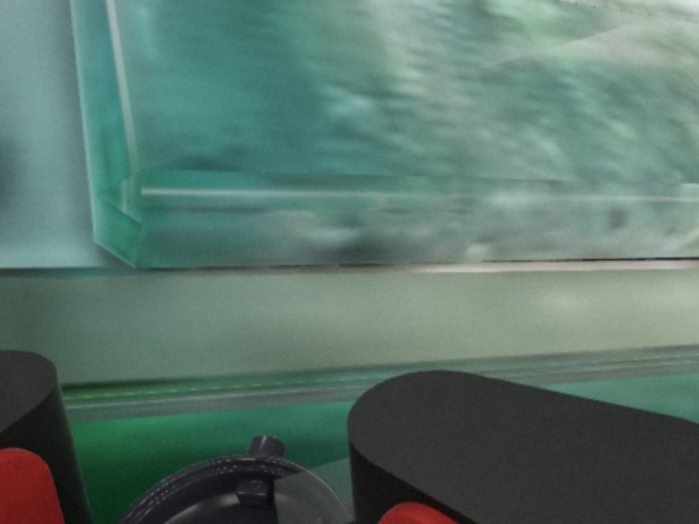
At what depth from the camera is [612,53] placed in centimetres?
33.8

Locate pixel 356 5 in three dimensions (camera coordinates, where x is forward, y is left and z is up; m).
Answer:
(0.305, -0.002, 0.094)

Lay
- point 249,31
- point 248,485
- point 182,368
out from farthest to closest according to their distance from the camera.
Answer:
point 249,31
point 182,368
point 248,485

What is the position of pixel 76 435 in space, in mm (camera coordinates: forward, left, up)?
(207, 67, -43)

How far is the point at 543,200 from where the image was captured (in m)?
0.266

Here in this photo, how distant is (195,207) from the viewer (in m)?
0.224

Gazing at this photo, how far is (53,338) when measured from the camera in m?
0.213

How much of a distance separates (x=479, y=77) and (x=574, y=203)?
0.059 meters

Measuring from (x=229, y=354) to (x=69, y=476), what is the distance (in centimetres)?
9.3

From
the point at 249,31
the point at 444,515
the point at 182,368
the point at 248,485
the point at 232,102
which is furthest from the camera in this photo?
the point at 249,31

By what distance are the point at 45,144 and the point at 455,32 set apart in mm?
151

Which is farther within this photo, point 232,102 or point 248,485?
point 232,102

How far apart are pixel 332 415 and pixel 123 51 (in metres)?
0.123

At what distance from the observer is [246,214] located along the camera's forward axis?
0.230 metres

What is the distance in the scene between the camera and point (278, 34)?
10.95 inches

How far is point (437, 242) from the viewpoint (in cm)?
25.9

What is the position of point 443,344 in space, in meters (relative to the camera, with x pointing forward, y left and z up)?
(0.248, -0.028, -0.025)

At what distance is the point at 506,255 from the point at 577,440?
0.170 metres

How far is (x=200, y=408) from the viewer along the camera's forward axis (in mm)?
219

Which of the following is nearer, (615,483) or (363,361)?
(615,483)

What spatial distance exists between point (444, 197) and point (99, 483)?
12.6 cm

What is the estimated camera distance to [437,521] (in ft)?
0.323

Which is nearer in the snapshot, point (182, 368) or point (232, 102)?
point (182, 368)
